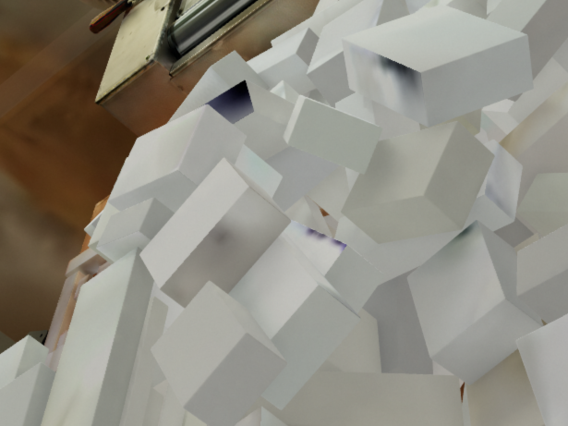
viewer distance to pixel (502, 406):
1.25 m
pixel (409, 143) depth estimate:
1.39 m
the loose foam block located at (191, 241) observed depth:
1.30 m
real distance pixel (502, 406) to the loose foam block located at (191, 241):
0.29 m
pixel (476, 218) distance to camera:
1.38 m
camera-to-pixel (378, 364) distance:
1.41 m
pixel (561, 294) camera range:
1.21 m
